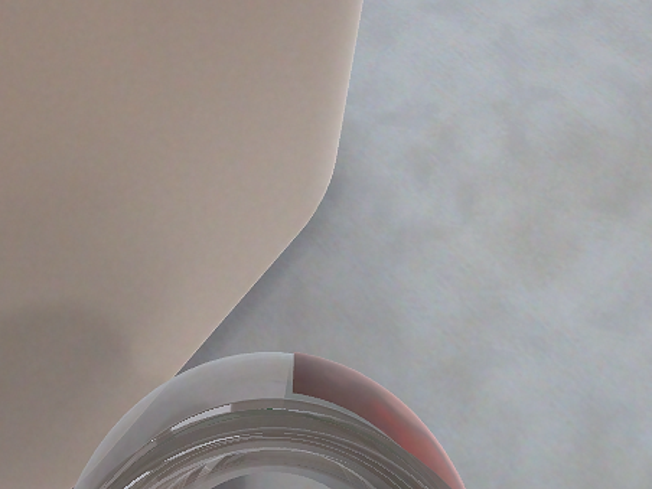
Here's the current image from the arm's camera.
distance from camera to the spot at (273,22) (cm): 12
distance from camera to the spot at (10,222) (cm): 9
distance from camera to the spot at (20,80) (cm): 7
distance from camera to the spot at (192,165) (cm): 13
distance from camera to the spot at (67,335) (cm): 13
